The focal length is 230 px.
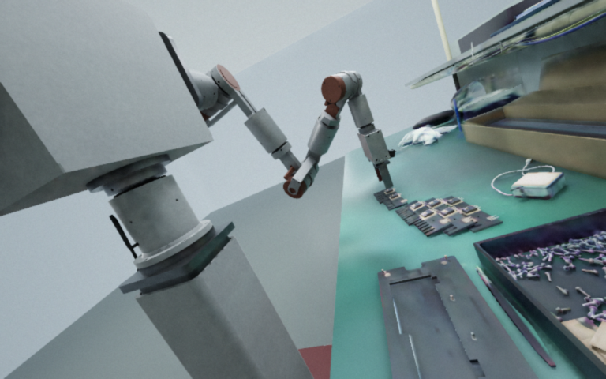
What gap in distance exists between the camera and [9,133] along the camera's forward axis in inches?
9.11

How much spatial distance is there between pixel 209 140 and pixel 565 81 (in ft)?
3.259

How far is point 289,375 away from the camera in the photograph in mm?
475

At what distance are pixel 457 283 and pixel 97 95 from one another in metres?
0.529

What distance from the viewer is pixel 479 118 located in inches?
32.76

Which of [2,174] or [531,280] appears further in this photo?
[531,280]

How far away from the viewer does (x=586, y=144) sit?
39.6 cm

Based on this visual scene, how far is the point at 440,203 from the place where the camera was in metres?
0.520

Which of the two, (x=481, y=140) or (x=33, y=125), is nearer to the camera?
(x=33, y=125)

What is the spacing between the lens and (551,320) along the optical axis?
211 millimetres

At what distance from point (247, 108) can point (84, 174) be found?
0.496 metres

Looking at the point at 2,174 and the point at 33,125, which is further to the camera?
the point at 2,174

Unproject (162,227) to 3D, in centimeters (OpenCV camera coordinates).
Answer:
(-22.3, 5.9, 36.8)

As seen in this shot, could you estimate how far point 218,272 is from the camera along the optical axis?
15.53 inches

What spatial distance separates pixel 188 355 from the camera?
404mm

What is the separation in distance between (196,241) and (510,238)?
0.466 metres

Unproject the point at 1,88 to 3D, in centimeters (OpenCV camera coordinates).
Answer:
(-27.9, -9.3, 21.6)
